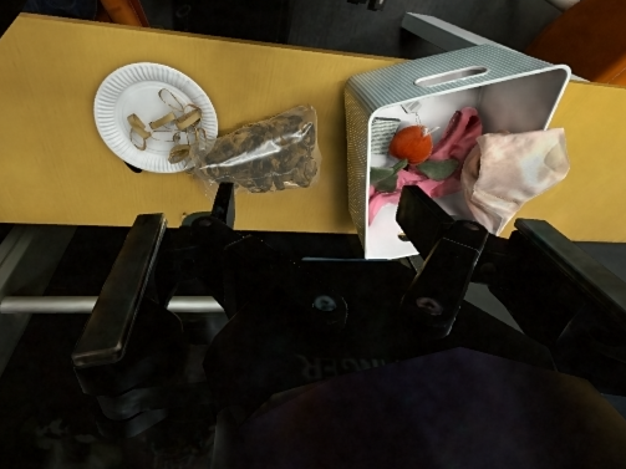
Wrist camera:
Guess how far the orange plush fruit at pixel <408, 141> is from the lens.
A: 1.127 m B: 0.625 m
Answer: B
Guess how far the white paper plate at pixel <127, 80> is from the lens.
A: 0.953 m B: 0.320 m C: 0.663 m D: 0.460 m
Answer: D
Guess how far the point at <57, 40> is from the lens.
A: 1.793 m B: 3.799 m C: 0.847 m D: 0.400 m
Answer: D
